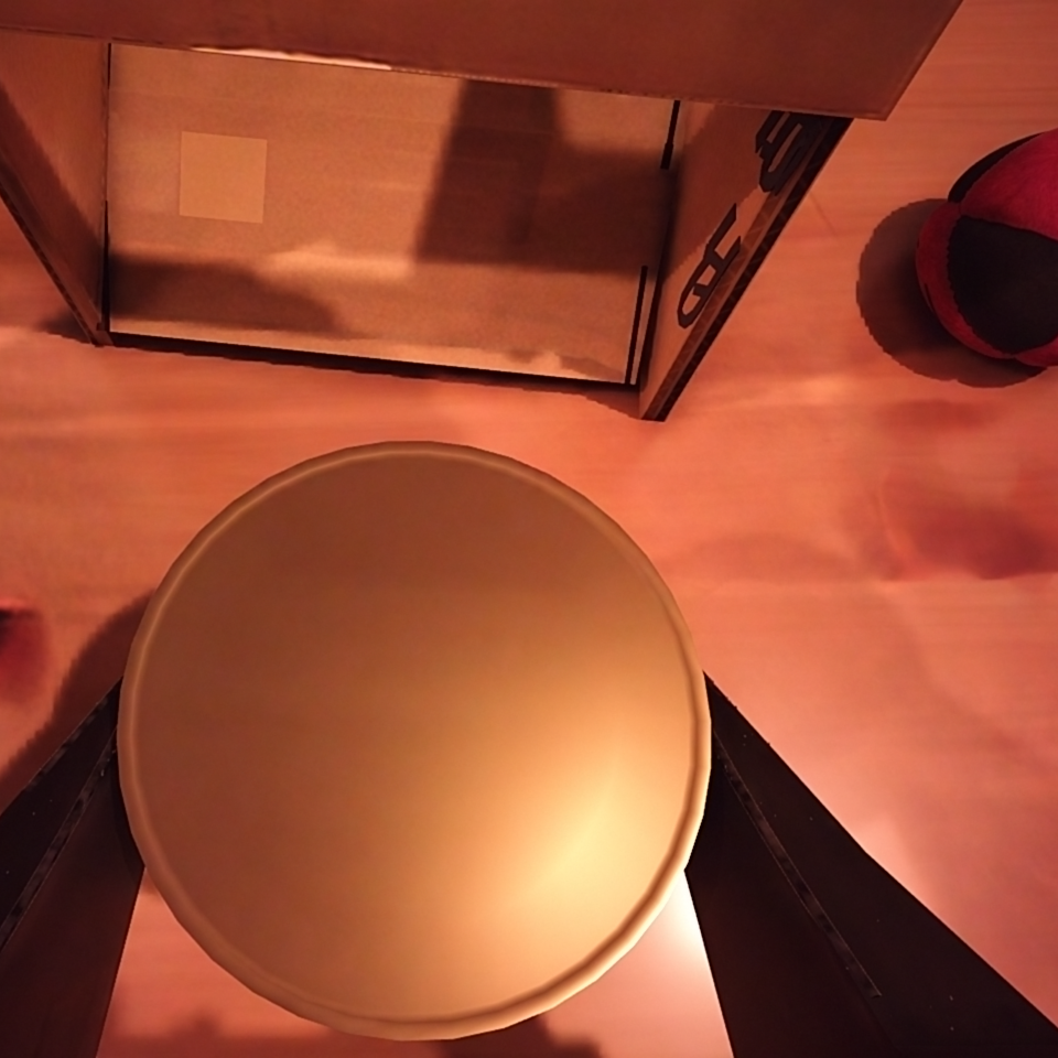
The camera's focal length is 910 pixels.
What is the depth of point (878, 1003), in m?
0.081
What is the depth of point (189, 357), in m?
0.236
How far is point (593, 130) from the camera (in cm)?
21.3
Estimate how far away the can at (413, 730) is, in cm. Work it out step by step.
Actual size: about 6.8 cm
Edges: (413, 440), (413, 1040)
Size in the image = 1040 - 440 = 600 px
Distance = focal length * actual size / size in the image = 910 * 6.8 / 600 = 10.3 cm
